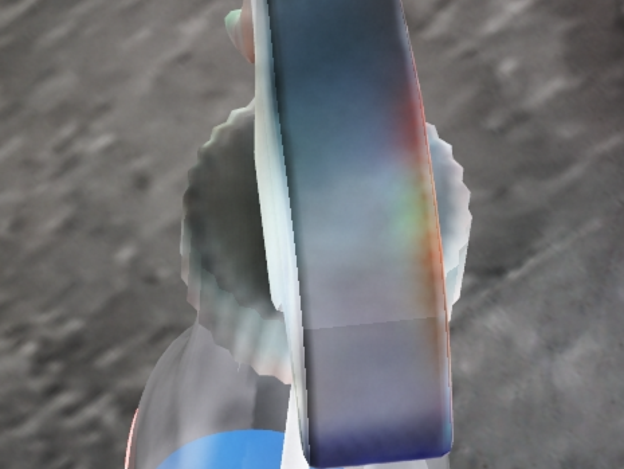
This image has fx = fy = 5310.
Of point (255,342) and point (431,32), the camera is farther from point (431,32).
The range offset of point (109,36) beyond point (439,168) is 27.6 cm.
Of the two, point (342,280) and point (615,160), the one nearest the camera is point (342,280).
From where the picture was taken, point (367,167) is about 65.9 cm away.
The distance from point (431,32) to point (439,168) is 28.1 cm.
